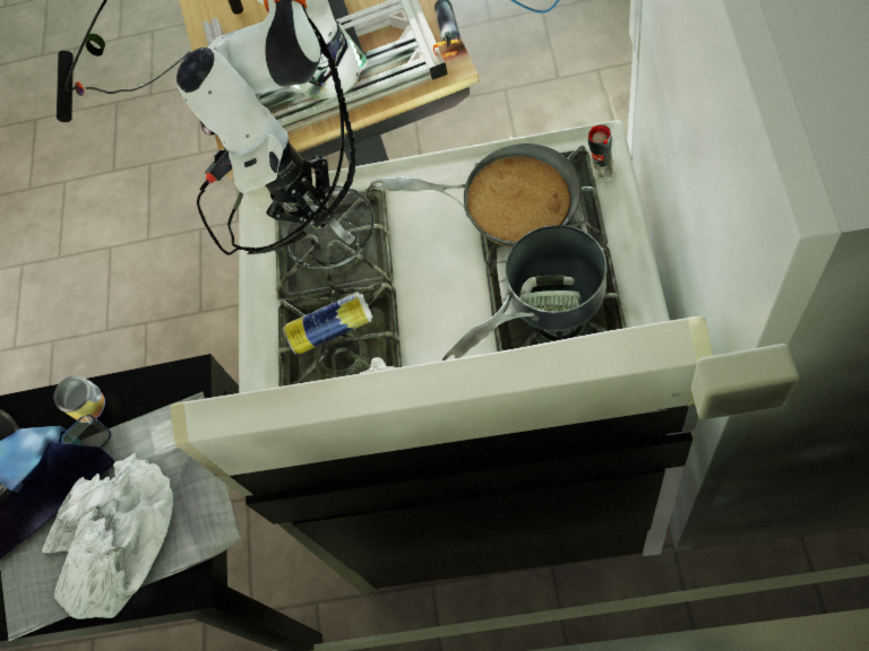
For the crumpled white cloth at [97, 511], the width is 0.20 metres.
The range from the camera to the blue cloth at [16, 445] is 1.76 metres.
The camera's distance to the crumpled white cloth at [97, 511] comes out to 1.64 metres.
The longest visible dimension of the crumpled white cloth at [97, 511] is 0.30 metres.
